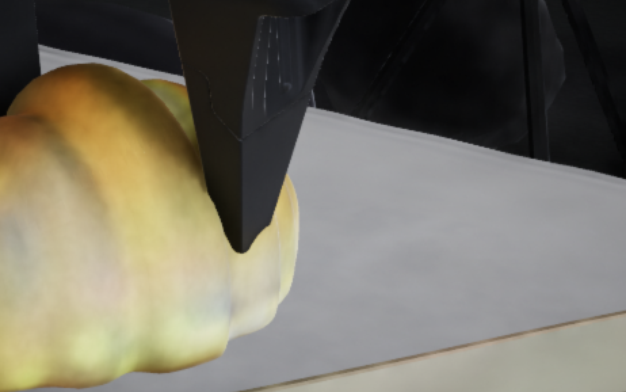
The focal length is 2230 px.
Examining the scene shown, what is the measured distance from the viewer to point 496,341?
45.5cm

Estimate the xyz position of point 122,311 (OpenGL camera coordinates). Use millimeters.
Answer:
(-38, -23, -444)

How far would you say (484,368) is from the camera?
455 millimetres

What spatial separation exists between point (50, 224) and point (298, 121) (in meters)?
0.06

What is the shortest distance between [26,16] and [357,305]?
196mm

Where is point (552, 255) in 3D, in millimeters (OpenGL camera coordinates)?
(76, -19, -705)

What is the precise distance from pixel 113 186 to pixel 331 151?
0.35 meters

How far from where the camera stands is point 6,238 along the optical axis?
0.44m

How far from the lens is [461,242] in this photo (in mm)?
712

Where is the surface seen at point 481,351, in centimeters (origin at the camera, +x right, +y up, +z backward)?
(3.4, -3.2, -45.3)

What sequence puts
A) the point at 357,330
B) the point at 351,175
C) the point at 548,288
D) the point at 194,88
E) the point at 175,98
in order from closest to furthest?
the point at 194,88
the point at 175,98
the point at 357,330
the point at 548,288
the point at 351,175

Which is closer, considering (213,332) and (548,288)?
(213,332)

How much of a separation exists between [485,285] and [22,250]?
263mm

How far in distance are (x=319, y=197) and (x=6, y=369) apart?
31.7 cm

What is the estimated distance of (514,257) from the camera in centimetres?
70.2

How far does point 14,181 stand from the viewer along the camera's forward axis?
0.44 m

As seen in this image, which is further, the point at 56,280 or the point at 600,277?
the point at 600,277

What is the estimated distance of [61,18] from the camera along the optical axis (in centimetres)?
210.1

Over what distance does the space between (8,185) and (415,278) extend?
0.831ft

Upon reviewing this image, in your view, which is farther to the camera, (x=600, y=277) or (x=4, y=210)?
(x=600, y=277)

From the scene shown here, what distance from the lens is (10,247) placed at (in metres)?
0.44

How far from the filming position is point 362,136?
0.82 meters

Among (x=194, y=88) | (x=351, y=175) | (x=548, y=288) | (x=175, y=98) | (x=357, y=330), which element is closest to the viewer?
(x=194, y=88)
